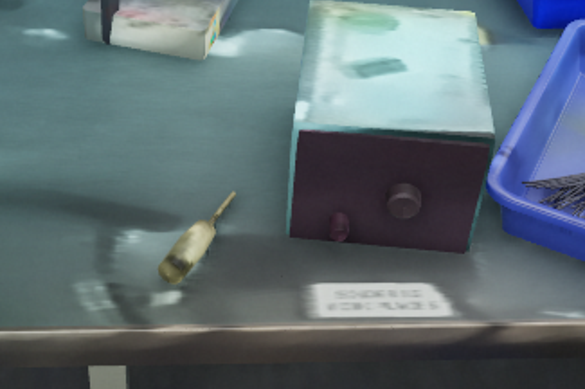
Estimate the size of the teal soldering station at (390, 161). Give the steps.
Actual size: about 18.2 cm
Opposite edges: (383, 246), (405, 7)
Size in pixels = sqrt((405 - 383)^2 + (246 - 7)^2) = 240 px
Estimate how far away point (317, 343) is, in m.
0.657
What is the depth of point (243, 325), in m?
0.648
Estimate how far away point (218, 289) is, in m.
0.674
